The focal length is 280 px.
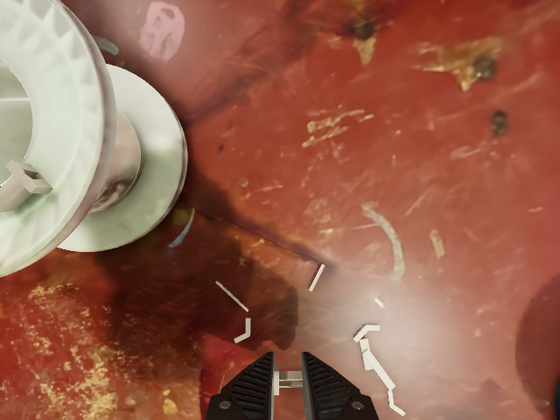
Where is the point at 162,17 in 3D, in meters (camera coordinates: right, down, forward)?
(-0.087, -0.143, 0.208)

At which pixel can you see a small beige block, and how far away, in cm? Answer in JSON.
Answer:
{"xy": [21, 191], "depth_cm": 11.0}

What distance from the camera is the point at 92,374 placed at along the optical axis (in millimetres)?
208

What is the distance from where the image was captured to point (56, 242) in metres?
0.115

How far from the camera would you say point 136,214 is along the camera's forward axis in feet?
0.641

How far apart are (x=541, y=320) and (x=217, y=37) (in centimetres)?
31.9

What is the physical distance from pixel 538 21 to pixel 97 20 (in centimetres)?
32.7

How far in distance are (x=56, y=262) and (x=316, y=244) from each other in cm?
19.3

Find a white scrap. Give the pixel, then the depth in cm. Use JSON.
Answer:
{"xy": [369, 359], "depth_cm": 20.4}

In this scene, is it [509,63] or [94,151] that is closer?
[94,151]

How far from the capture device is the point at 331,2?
0.208 meters

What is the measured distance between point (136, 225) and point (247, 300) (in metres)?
0.096

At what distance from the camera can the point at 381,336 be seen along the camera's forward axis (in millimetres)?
208

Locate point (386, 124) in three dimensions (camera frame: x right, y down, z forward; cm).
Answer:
(7.9, -6.3, 20.8)

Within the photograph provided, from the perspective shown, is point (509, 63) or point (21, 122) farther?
point (509, 63)

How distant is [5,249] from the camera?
0.115 metres

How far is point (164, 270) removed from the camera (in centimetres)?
20.8

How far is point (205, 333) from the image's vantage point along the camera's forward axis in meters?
0.208

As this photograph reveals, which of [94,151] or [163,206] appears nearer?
[94,151]
